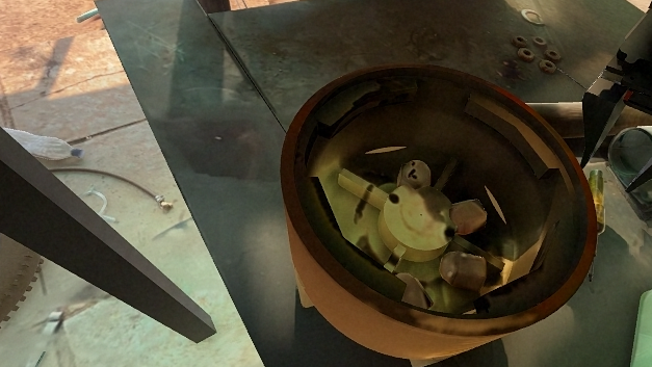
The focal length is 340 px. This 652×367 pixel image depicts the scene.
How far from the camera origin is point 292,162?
132 mm

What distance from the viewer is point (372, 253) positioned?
17.0cm

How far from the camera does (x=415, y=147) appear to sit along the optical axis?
206 millimetres

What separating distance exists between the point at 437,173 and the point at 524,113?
0.06m

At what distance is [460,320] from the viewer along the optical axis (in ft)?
0.32

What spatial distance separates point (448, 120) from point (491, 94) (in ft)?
0.09

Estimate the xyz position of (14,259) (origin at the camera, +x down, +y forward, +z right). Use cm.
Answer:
(20.4, 105.3, -78.3)

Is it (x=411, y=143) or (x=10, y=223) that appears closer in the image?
(x=411, y=143)

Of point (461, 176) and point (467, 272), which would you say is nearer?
point (467, 272)

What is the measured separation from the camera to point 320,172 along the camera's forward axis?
0.18m

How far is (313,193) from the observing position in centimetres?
13.0

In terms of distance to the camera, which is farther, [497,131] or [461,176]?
[461,176]

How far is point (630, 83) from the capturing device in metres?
0.17

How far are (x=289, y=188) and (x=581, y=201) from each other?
0.12m

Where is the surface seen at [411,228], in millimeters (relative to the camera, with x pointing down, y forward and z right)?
(23, 164, 45)

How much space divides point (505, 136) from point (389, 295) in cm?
11.1

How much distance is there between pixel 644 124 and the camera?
11.42 inches
